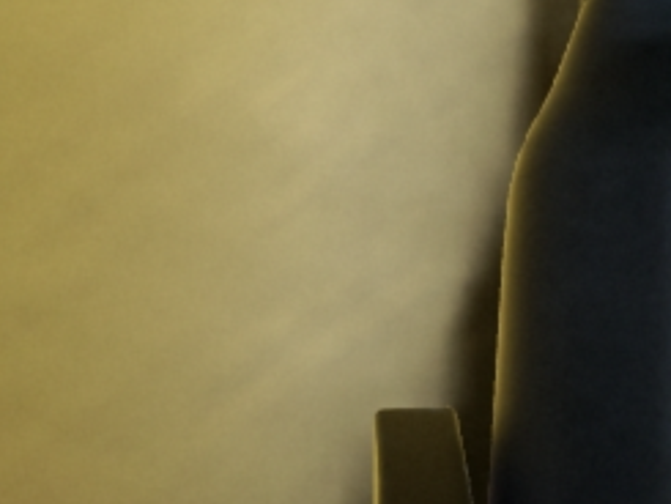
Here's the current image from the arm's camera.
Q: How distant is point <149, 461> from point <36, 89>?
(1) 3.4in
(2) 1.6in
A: (2) 1.6in
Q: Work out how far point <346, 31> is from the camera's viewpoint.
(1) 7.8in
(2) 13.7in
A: (1) 7.8in
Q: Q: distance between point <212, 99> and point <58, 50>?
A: 0.7in.
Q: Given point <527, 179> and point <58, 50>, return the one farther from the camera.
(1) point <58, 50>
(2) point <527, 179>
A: (1) point <58, 50>
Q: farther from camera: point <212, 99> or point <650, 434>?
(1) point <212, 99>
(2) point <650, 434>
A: (1) point <212, 99>
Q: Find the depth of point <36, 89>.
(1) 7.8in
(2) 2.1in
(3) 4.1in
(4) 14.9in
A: (1) 7.8in
